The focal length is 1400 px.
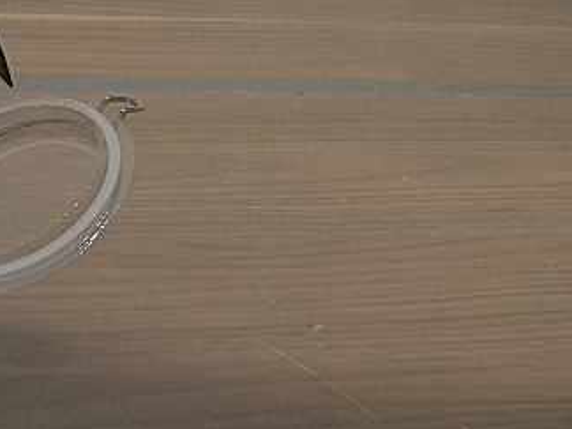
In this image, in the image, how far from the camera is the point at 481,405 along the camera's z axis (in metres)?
0.52

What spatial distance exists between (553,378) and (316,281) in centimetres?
10.2

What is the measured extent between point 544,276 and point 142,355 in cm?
18.8

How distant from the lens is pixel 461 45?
838 millimetres

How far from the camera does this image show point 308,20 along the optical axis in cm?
84.3

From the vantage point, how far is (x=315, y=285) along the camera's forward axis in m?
0.57

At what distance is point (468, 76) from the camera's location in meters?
0.80

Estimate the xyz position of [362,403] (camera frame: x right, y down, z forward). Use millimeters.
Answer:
(27, 67, 506)

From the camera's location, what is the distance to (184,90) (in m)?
0.73

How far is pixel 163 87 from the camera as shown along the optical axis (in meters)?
0.73

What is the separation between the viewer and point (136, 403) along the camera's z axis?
488 mm

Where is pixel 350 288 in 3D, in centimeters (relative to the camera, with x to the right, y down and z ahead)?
(2.6, 3.0, 57.4)

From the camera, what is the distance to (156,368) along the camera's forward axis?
50.8cm

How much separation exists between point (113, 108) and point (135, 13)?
13.7 cm

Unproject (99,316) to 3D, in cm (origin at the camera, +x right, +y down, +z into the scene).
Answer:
(-7.1, 3.9, 53.2)
